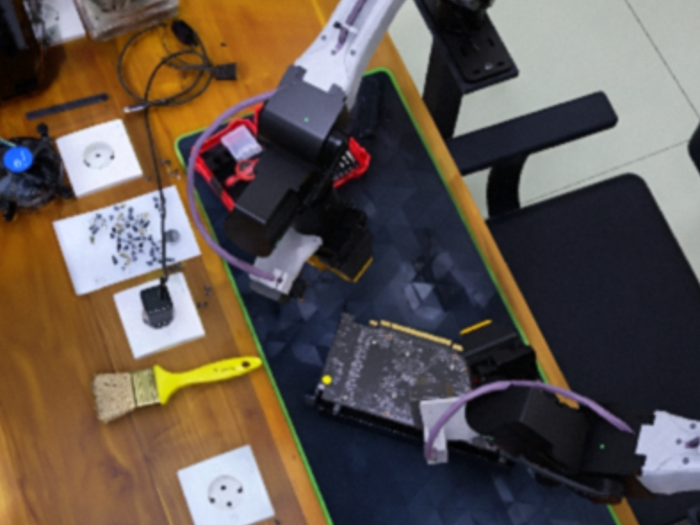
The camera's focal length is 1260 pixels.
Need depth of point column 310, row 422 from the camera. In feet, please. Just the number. 4.7
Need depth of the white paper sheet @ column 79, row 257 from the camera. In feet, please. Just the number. 4.9
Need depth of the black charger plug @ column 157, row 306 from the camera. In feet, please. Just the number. 4.7
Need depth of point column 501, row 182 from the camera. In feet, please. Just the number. 6.0
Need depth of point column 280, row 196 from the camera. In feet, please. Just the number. 4.0
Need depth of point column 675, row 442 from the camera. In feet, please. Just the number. 3.6
